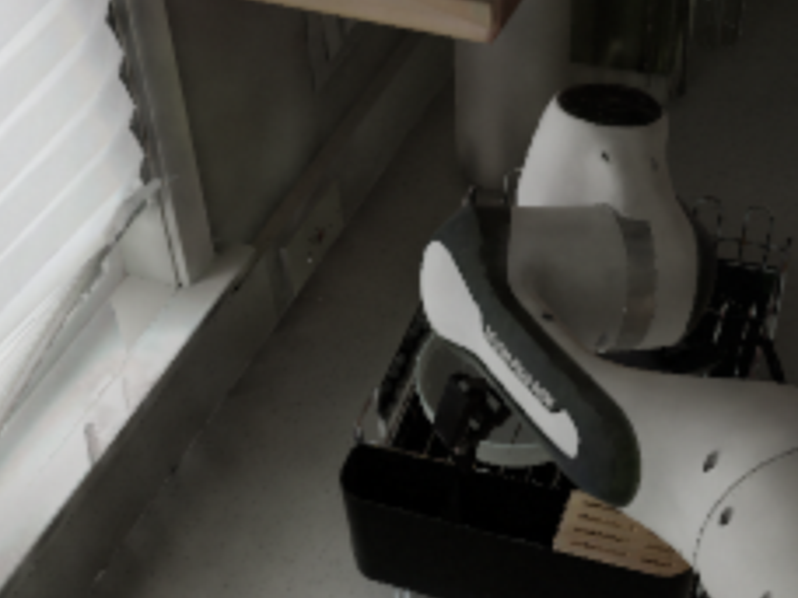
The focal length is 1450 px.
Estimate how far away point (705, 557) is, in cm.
71.5
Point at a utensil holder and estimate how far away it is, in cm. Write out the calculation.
Position in the image: (386, 529)
Endpoints: (343, 495), (692, 586)
Apparent size = √((692 − 343)² + (586 − 495)²) = 361 px
Physical size ≈ 29.1 cm
Distance = focal length × physical size / apparent size = 1450 × 29.1 / 361 = 116.9 cm
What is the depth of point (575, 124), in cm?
92.7
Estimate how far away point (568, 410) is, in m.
0.784
